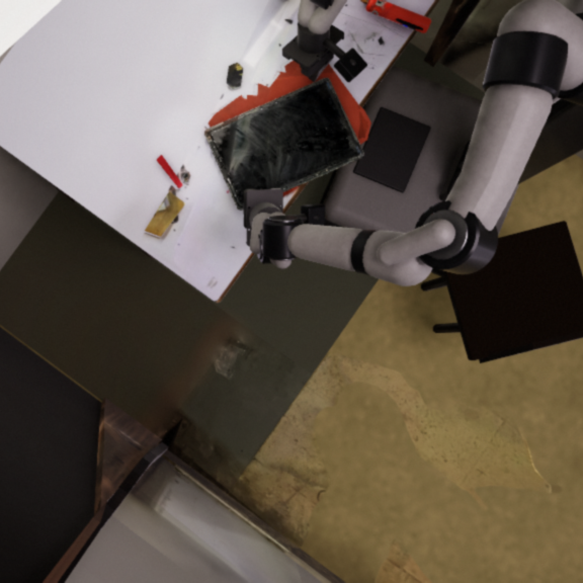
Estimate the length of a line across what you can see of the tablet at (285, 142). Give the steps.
Physical size ~ 26.6 cm
Edge pixels: (220, 171), (347, 116)
Size in pixels = sqrt((347 - 220)**2 + (171 - 116)**2) = 138 px
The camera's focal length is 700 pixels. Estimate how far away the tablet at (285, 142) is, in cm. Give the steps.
Distance = focal length * physical size / size in pixels = 700 * 26.6 / 138 = 134.9 cm
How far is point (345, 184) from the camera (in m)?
1.917
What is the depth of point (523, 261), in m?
1.618
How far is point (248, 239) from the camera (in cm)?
125.4
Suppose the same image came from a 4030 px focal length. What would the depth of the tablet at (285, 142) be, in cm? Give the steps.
Distance = focal length * physical size / size in pixels = 4030 * 26.6 / 138 = 776.8 cm
